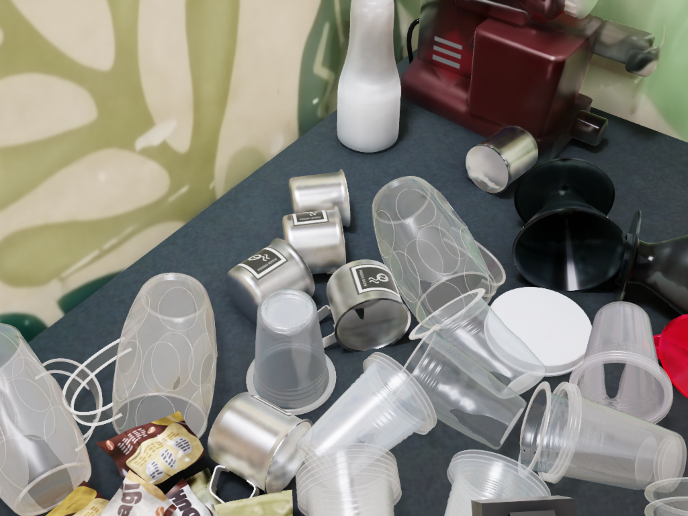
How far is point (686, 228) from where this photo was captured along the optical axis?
739mm

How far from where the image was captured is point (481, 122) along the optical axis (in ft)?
2.73

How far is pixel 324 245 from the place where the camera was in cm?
65.5

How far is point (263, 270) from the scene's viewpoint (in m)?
0.62

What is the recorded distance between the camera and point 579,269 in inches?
26.82

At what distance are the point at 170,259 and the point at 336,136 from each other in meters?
0.24

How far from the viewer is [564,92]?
778 mm

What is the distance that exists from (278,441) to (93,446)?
151 mm

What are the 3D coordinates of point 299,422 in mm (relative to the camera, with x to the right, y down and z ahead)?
(-30, 110, 517)

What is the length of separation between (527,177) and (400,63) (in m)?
0.32

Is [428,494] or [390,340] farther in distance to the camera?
[390,340]

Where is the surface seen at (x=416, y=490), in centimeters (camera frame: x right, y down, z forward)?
(5.0, 16.1, 54.1)

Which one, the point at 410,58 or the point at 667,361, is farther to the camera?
the point at 410,58

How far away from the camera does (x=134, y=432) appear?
529mm

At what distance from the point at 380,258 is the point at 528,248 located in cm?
13.1

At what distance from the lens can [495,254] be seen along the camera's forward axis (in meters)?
0.71

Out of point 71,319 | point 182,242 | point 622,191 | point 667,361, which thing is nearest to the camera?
point 667,361
